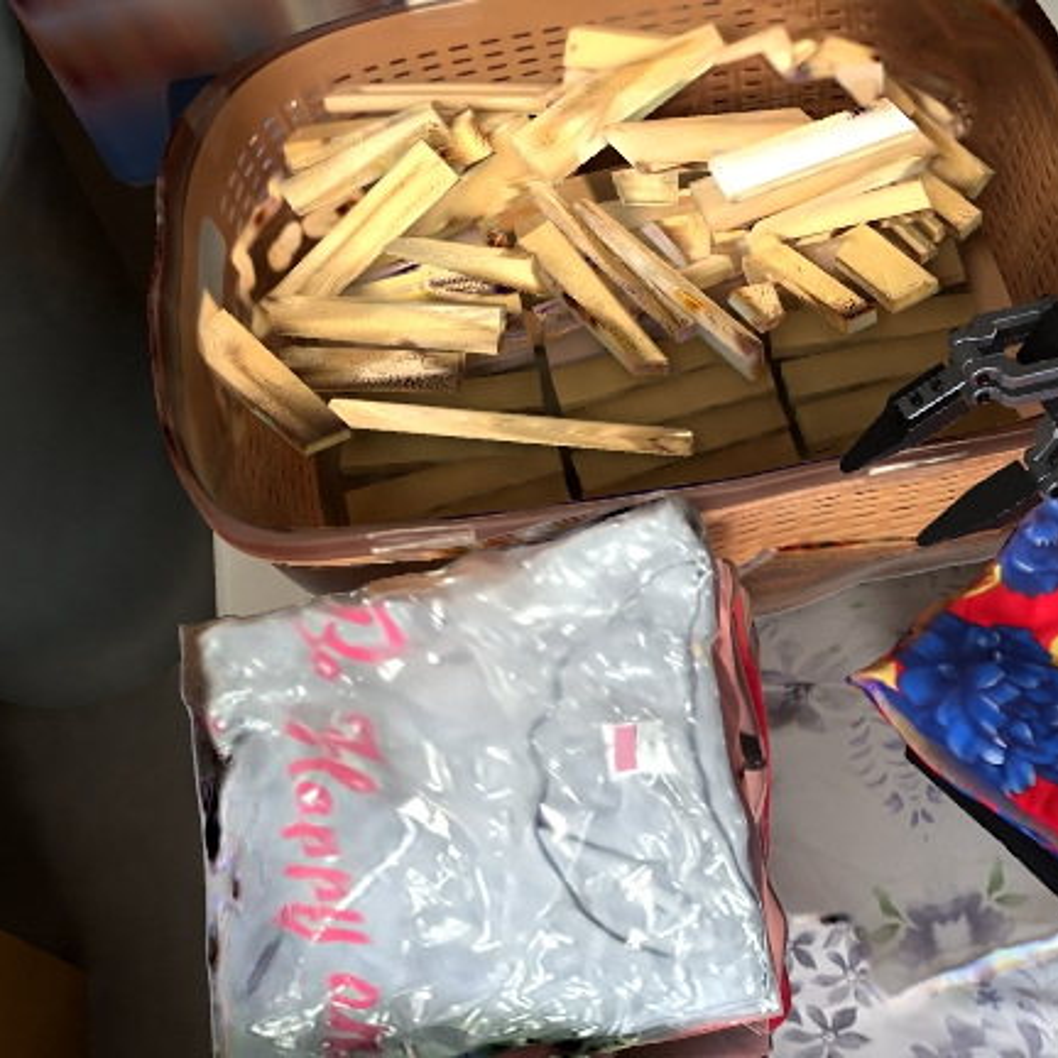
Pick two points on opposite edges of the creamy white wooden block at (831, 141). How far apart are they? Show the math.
Real size ≈ 13.1 cm
Opposite edges: (717, 183), (906, 115)
Size in pixels = √((906 − 717)² + (183 − 115)²) = 201 px
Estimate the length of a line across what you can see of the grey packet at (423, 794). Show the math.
Real size ≈ 24.3 cm
Opposite edges: (201, 823), (727, 755)
Size in pixels = √((727 − 201)² + (823 − 755)²) = 530 px
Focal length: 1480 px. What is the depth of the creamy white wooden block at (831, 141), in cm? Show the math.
Distance from the camera = focal length × real size / size in pixels = 1480 × 13.1 / 201 = 96.5 cm
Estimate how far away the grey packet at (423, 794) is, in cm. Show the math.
Distance from the camera = focal length × real size / size in pixels = 1480 × 24.3 / 530 = 67.9 cm
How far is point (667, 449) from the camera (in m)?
0.889
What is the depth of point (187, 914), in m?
1.609
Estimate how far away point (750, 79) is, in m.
1.020
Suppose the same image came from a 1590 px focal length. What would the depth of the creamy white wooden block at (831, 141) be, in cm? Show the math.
Distance from the camera = focal length × real size / size in pixels = 1590 × 13.1 / 201 = 103.6 cm
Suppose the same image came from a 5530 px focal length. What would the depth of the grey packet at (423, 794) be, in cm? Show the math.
Distance from the camera = focal length × real size / size in pixels = 5530 × 24.3 / 530 = 253.5 cm
